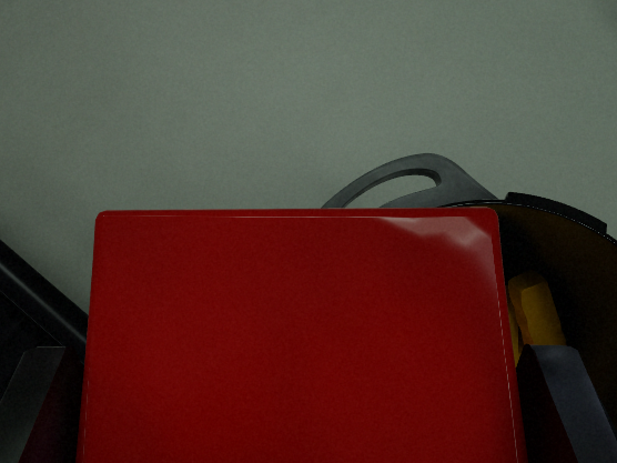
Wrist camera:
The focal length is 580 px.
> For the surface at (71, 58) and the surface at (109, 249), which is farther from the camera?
the surface at (71, 58)
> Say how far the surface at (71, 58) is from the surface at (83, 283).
approx. 10.7 centimeters
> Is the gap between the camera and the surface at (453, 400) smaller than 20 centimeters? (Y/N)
Y
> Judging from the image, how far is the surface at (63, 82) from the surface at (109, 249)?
approx. 21.5 centimeters
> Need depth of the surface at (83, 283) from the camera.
approx. 25.1 centimeters
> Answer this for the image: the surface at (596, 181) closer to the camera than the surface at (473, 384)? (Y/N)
N
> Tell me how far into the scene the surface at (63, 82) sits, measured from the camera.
approx. 26.9 centimeters
